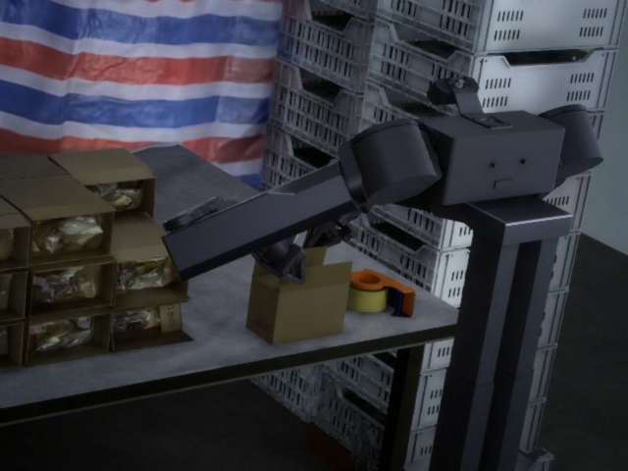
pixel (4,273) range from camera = 2.73 m
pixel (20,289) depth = 2.79 m
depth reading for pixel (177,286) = 3.03 m
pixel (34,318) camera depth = 2.82 m
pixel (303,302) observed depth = 3.07 m
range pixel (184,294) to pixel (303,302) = 0.24 m
